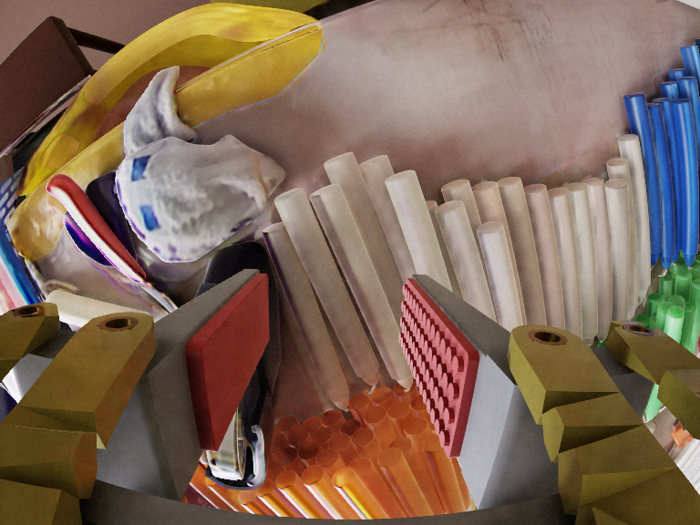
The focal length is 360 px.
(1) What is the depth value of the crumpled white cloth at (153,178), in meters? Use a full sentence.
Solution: In camera coordinates, the crumpled white cloth at (153,178) has a depth of 0.212 meters.
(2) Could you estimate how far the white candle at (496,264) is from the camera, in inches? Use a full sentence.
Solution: The range from the camera to the white candle at (496,264) is 10.6 inches.
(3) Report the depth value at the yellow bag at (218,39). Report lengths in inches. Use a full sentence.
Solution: In camera coordinates, the yellow bag at (218,39) has a depth of 12.3 inches.
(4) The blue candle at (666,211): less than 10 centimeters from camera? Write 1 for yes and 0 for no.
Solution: 0
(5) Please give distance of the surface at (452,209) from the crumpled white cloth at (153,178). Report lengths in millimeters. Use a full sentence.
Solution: The crumpled white cloth at (153,178) lies at a distance from the surface at (452,209) of about 208 millimeters.
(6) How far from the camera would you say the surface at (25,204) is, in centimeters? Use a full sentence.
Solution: From the viewpoint of this photo, the surface at (25,204) is 24.7 centimeters away.
